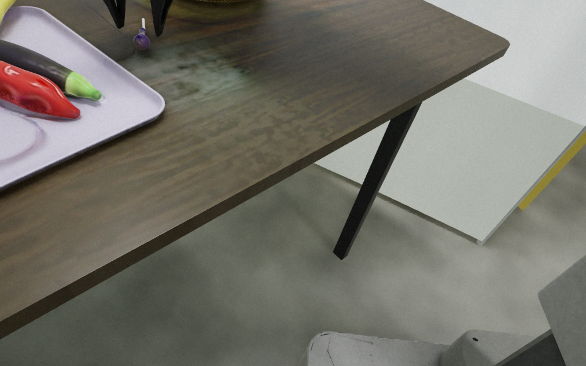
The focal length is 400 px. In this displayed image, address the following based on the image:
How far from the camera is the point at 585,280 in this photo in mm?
308

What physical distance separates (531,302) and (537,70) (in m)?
0.734

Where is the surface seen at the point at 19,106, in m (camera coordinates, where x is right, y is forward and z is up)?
(-0.288, 0.423, 0.081)

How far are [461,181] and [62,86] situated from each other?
1.148m

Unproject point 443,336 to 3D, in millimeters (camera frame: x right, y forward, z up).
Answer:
(430, 1146, -437)

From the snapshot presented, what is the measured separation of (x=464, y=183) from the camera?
50.03 inches

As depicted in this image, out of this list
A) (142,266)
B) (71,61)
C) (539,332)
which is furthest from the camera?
(539,332)

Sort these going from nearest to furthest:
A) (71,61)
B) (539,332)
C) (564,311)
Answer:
(564,311) < (71,61) < (539,332)

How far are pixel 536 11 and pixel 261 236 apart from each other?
0.933 m

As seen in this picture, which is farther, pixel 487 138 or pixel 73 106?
pixel 487 138

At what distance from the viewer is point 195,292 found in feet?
3.634

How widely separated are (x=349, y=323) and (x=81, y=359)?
67.9 centimetres

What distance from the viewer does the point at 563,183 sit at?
1723mm

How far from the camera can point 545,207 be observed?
1597 millimetres

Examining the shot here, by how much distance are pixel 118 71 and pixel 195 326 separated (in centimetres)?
75.1

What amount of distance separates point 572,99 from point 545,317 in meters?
0.682

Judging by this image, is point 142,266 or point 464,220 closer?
point 142,266

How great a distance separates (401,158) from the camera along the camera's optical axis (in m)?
1.318

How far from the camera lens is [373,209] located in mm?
1431

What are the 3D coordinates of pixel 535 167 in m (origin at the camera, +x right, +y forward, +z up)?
(0.684, 1.134, 0.042)

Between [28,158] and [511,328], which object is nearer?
[28,158]

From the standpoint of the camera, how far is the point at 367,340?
839 mm

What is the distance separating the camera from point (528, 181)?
1.167 m
